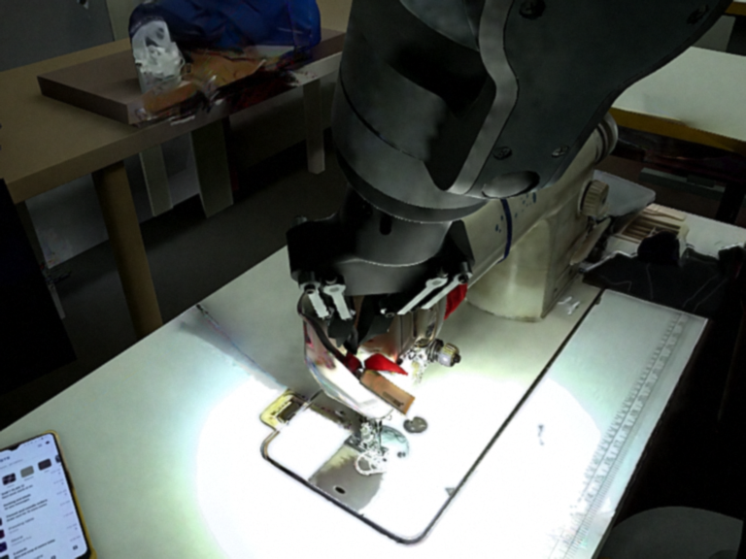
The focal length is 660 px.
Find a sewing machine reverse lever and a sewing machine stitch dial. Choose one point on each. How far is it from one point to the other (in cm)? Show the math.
Sewing machine reverse lever: pixel (597, 229), depth ≈ 80.8 cm
Sewing machine stitch dial: pixel (589, 193), depth ≈ 76.2 cm
Gap in the image plane ≈ 4.6 cm
Depth gap = 80.8 − 76.2 = 4.6 cm
Straight-line distance = √(gap in the image plane² + depth gap²) = √(4.6² + 4.6²) = 6.5 cm
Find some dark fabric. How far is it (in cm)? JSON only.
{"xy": [704, 286], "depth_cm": 82.9}
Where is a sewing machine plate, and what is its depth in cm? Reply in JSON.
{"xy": [334, 478], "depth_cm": 60.3}
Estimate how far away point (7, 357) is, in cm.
124.0
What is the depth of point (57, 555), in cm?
53.2
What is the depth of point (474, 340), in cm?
76.4
